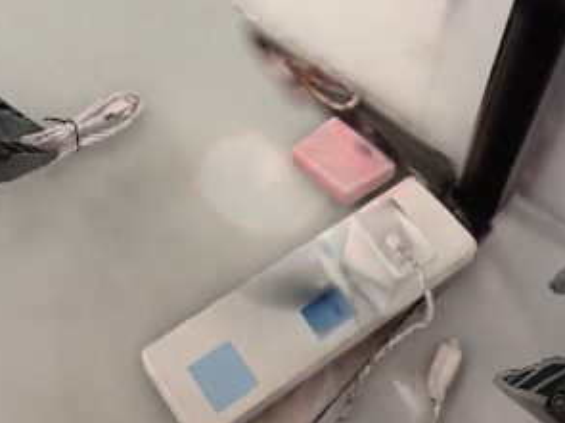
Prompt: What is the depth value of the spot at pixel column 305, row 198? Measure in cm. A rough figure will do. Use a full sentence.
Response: Along the camera's viewing axis, the spot at pixel column 305, row 198 is 59 cm out.

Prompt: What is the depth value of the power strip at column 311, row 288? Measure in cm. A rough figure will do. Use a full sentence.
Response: Along the camera's viewing axis, the power strip at column 311, row 288 is 53 cm out.

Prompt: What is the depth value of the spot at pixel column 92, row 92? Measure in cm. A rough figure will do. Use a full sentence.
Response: Along the camera's viewing axis, the spot at pixel column 92, row 92 is 64 cm out.

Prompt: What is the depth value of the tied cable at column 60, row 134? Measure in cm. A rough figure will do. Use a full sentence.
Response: Along the camera's viewing axis, the tied cable at column 60, row 134 is 57 cm out.

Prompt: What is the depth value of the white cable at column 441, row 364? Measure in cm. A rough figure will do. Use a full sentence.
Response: Along the camera's viewing axis, the white cable at column 441, row 364 is 53 cm out.

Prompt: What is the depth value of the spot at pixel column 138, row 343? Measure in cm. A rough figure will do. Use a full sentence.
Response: Along the camera's viewing axis, the spot at pixel column 138, row 343 is 54 cm out.

